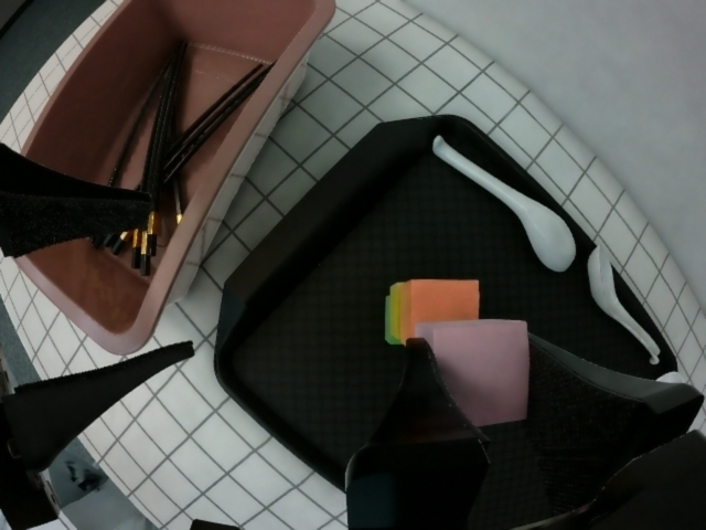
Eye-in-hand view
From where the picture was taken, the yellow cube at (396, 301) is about 7.6 in away.
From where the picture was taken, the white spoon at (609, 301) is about 9.9 in away.
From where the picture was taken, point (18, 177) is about 2.8 in away.
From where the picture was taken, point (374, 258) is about 10.3 in away.
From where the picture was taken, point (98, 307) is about 7.4 in away.
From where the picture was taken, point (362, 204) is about 9.9 in away.
